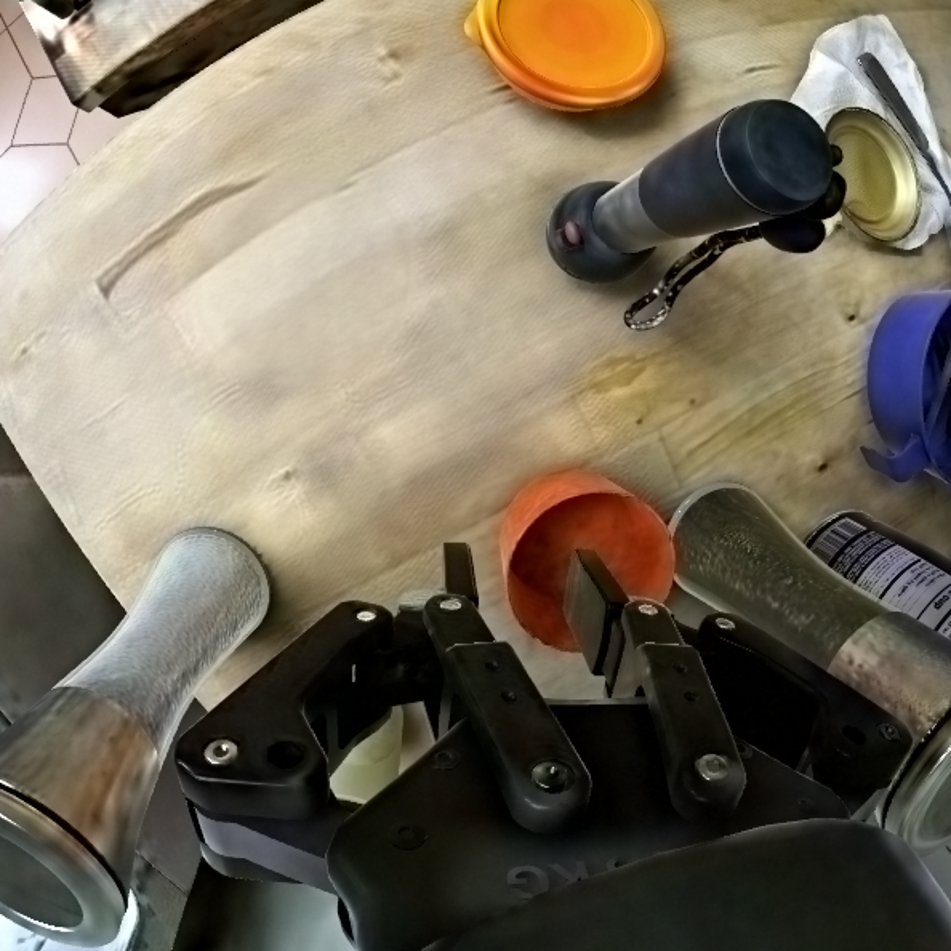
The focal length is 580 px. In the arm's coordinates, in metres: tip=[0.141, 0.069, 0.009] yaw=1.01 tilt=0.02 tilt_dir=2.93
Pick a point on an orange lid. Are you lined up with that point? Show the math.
Orange lid: pixel (581, 20)
Spot straight below the gripper: (483, 487)
Offset right in the image ≈ 0.024 m
Offset up in the image ≈ 0.215 m
Image right, in the arm's axes = (cos(yaw), sin(yaw)) = (cos(1.01), sin(1.01)) = (0.532, 0.847)
Image up, in the arm's axes = (-sin(yaw), cos(yaw)) = (-0.847, 0.532)
Move = offset right · image right + offset up · image up = 0.024 · (0.532, 0.847) + 0.215 · (-0.847, 0.532) = (-0.169, 0.135) m
New position = tip + move = (0.141, 0.069) + (-0.169, 0.135) = (-0.028, 0.204) m
Length of the move = √((-0.169)² + 0.135²) = 0.216 m
Lined up (within 0.02 m)? 0.216 ≥ 0.02, so no
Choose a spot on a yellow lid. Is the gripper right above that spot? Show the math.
Yellow lid: pixel (890, 176)
Spot straight below the gripper: (483, 487)
Offset right in the image ≈ 0.213 m
Offset up in the image ≈ 0.201 m
Image right, in the arm's axes = (cos(yaw), sin(yaw)) = (cos(1.01), sin(1.01)) = (0.532, 0.847)
Image up, in the arm's axes = (-sin(yaw), cos(yaw)) = (-0.847, 0.532)
Move = offset right · image right + offset up · image up = 0.213 · (0.532, 0.847) + 0.201 · (-0.847, 0.532) = (-0.057, 0.287) m
New position = tip + move = (0.141, 0.069) + (-0.057, 0.287) = (0.084, 0.356) m
Length of the move = √((-0.057)² + 0.287²) = 0.293 m
Lined up (within 0.02 m)? 0.293 ≥ 0.02, so no
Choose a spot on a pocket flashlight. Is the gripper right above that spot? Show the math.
Pocket flashlight: pixel (591, 224)
Spot straight below the gripper: (483, 487)
Offset right in the image ≈ 0.026 m
Offset up in the image ≈ 0.114 m
Image right, in the arm's axes = (cos(yaw), sin(yaw)) = (cos(1.01), sin(1.01)) = (0.532, 0.847)
Image up, in the arm's axes = (-sin(yaw), cos(yaw)) = (-0.847, 0.532)
Move = offset right · image right + offset up · image up = 0.026 · (0.532, 0.847) + 0.114 · (-0.847, 0.532) = (-0.083, 0.083) m
New position = tip + move = (0.141, 0.069) + (-0.083, 0.083) = (0.058, 0.152) m
Length of the move = √((-0.083)² + 0.083²) = 0.117 m
Lined up (within 0.02 m)? 0.117 ≥ 0.02, so no
